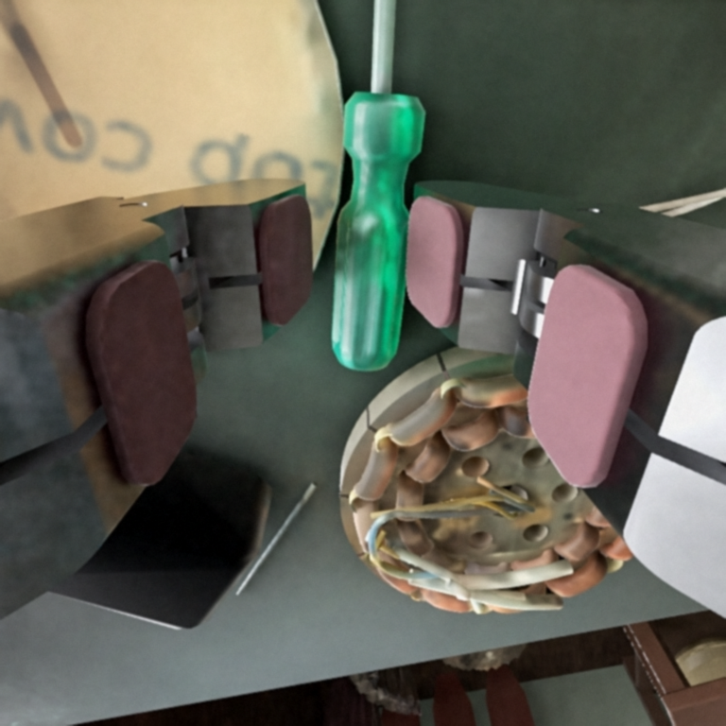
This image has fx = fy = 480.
Q1. Report the depth value at the thin pale grey rod @ <302, 500>. In mm, please.
A1. Approx. 214 mm.

Q2. Find the depth of the large green screwdriver @ <379, 189>. In mm, please.
A2. Approx. 139 mm.

Q3. Say how far the surface at <668, 139> is from the thin pale grey rod @ <302, 500>. In mm, please.
A3. Approx. 192 mm.

Q4. What's the range from the camera to the surface at <314, 665> in mm?
A4. Approx. 276 mm.

Q5. Between the large green screwdriver @ <379, 189> and the surface at <314, 665>, how far is it in mm?
A5. Approx. 266 mm.

Q6. i need the depth for the surface at <106, 469>
In mm, please.
A6. Approx. 60 mm.

